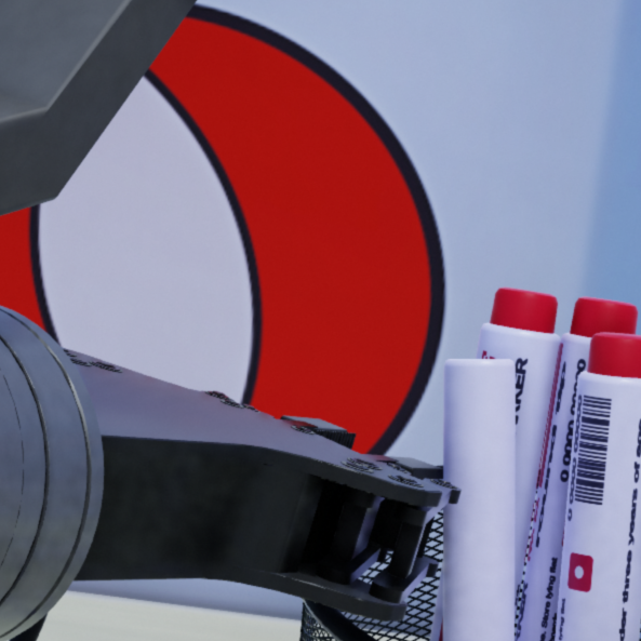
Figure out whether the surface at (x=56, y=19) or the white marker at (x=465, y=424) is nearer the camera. surface at (x=56, y=19)
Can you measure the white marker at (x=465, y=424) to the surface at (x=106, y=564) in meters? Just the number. 0.122
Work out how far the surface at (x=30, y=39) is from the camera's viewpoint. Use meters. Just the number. 0.422
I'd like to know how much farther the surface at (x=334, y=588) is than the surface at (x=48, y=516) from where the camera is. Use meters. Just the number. 0.074
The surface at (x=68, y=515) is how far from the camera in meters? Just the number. 0.432
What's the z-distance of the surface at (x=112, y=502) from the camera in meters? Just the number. 0.456
